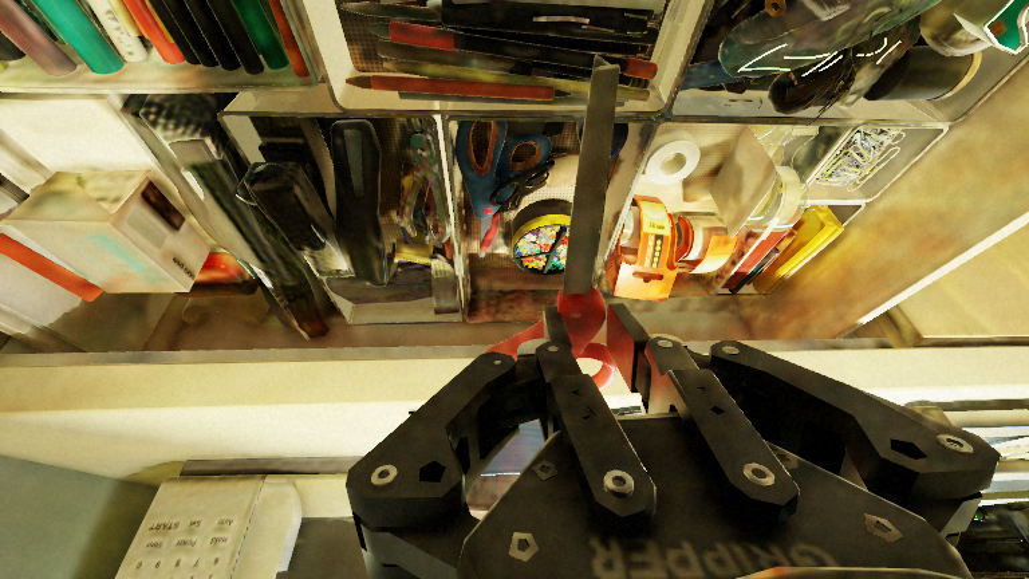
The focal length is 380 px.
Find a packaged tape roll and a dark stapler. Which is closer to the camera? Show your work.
Packaged tape roll: at (643, 227), depth ≈ 36.6 cm
Dark stapler: at (349, 174), depth ≈ 31.6 cm
Depths: 31.6 < 36.6
Closer: dark stapler
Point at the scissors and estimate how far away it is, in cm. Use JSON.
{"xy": [588, 185], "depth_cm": 10.2}
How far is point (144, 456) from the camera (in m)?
0.371
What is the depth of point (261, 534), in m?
0.341
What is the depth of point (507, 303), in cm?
51.0
